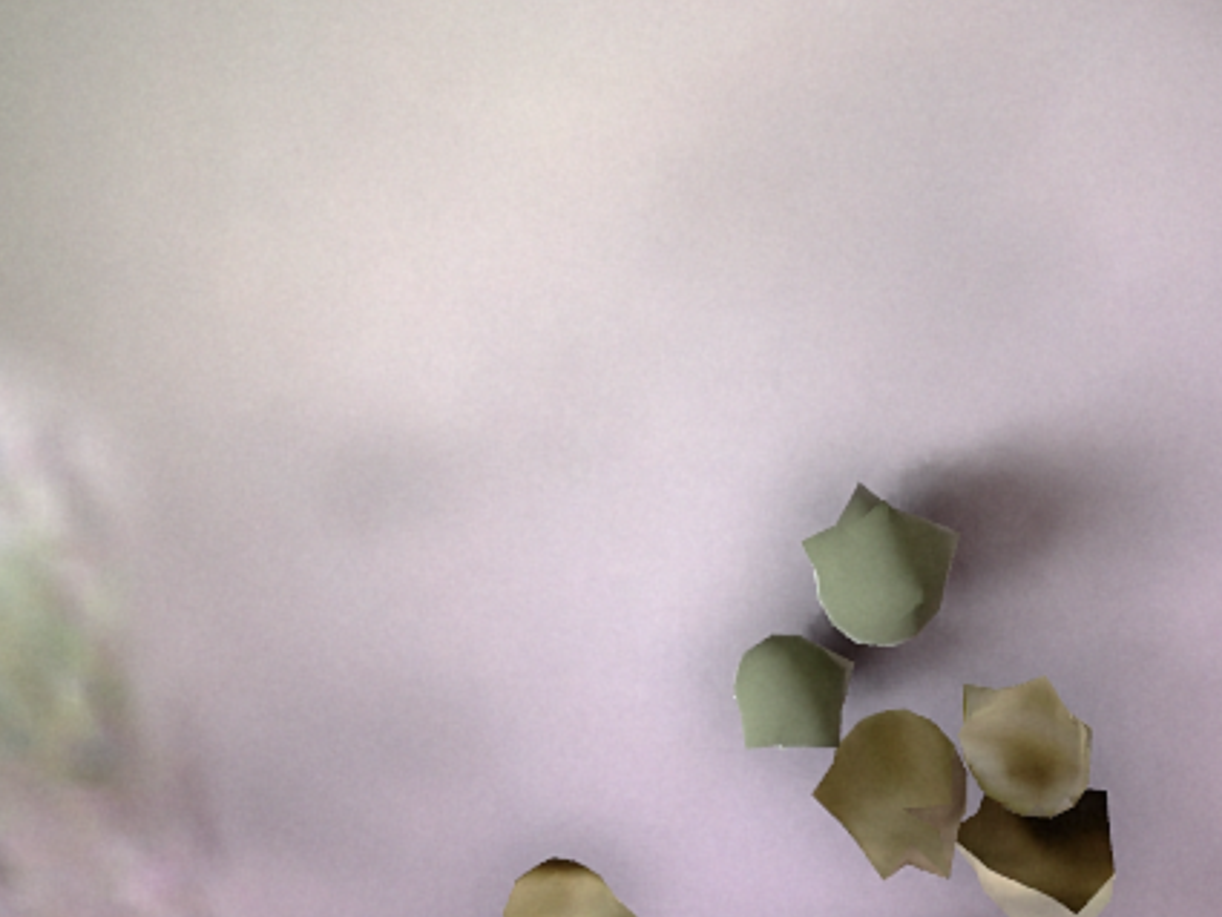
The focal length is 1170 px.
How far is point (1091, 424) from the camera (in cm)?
11.2
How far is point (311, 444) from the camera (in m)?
0.11
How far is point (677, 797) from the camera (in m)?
0.13
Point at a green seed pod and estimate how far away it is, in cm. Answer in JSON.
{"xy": [861, 593], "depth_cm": 10.5}
